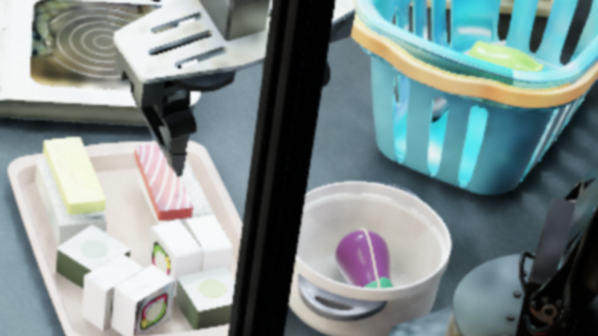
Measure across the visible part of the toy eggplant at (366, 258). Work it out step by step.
True size ≈ 3.8 cm
Edges: (336, 260), (391, 257)
Size in pixels = √((391 − 336)² + (260 − 257)²) = 55 px
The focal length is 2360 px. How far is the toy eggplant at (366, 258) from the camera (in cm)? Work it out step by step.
Distance from the camera = focal length × true size / size in pixels = 2360 × 3.8 / 55 = 163.1 cm
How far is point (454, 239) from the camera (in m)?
1.720
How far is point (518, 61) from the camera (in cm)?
180.9
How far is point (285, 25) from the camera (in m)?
1.022
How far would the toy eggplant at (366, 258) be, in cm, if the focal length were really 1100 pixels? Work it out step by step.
Distance from the camera = focal length × true size / size in pixels = 1100 × 3.8 / 55 = 76.0 cm
